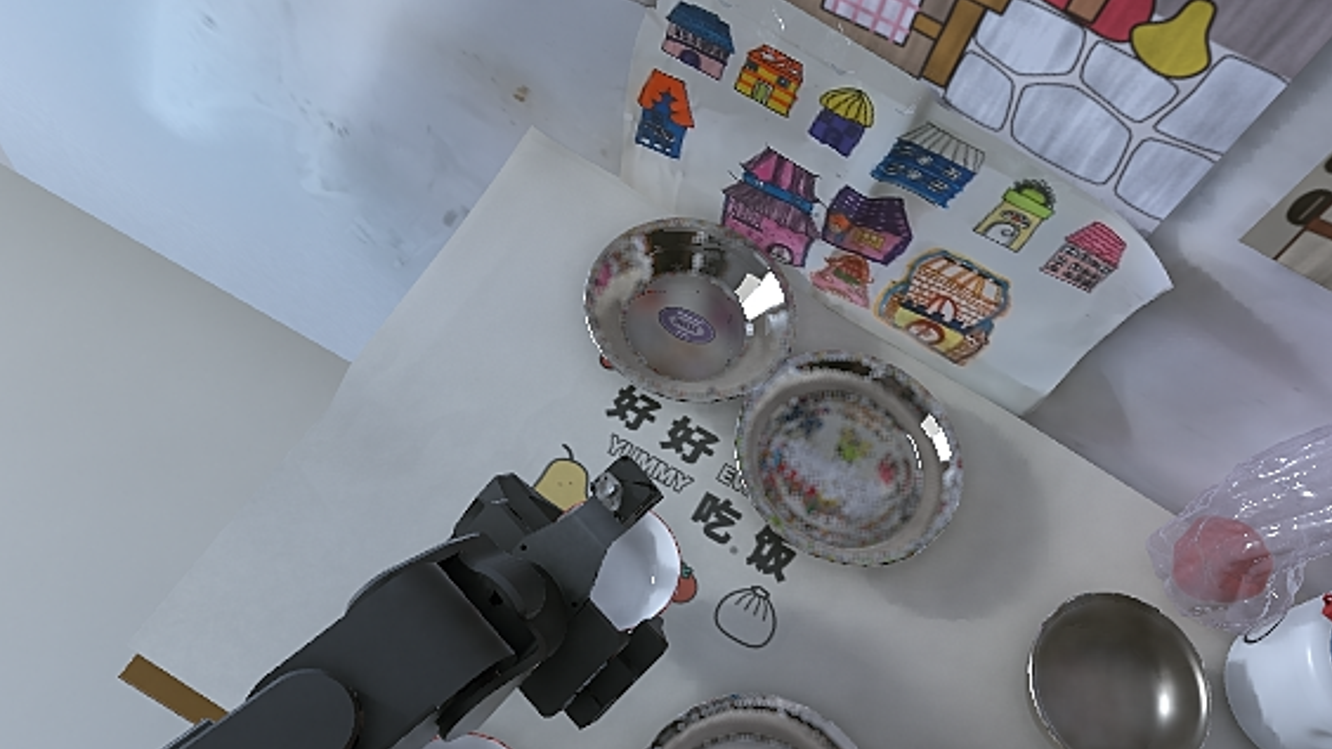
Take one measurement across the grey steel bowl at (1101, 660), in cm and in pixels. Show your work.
Actual size ≈ 12.5 cm
Edges: (1027, 656), (1211, 718)
Size in pixels = √((1211 - 1027)² + (718 - 656)²) = 194 px
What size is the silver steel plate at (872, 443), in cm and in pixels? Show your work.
Actual size ≈ 15.6 cm
Edges: (770, 379), (932, 542)
Size in pixels = √((932 - 770)² + (542 - 379)²) = 230 px
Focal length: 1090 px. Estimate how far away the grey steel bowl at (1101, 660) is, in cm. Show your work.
Distance from the camera = focal length · actual size / size in pixels = 1090 · 12.5 / 194 = 70.2 cm
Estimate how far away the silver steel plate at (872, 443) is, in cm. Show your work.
Distance from the camera = focal length · actual size / size in pixels = 1090 · 15.6 / 230 = 73.9 cm
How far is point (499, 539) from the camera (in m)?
0.569
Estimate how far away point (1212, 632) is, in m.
0.770
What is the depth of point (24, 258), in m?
1.377
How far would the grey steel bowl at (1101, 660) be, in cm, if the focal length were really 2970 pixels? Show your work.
Distance from the camera = focal length · actual size / size in pixels = 2970 · 12.5 / 194 = 191.4 cm
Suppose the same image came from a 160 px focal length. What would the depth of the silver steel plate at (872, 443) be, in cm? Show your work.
Distance from the camera = focal length · actual size / size in pixels = 160 · 15.6 / 230 = 10.9 cm
